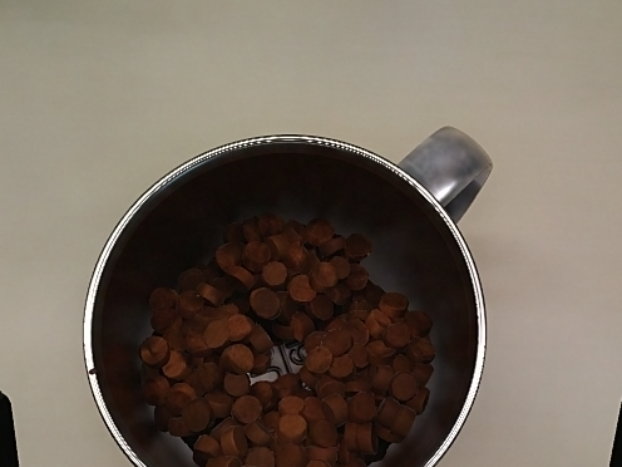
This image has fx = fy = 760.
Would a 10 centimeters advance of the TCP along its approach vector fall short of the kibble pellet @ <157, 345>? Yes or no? No.
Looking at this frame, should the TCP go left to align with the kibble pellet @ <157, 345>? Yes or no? Yes.
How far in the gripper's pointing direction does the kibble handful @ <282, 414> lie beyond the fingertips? 5.7 centimeters.
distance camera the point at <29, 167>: 24.7 centimeters.
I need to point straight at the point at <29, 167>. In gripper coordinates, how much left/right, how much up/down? 9.1 centimeters left, 1.4 centimeters up.
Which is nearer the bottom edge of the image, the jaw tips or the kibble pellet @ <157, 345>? The jaw tips.
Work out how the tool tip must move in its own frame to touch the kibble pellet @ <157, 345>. 3.8 centimeters left, 1.5 centimeters down, 6.4 centimeters forward.
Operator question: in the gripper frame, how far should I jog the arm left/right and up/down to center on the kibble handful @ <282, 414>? 0.7 centimeters left, 3.1 centimeters down.
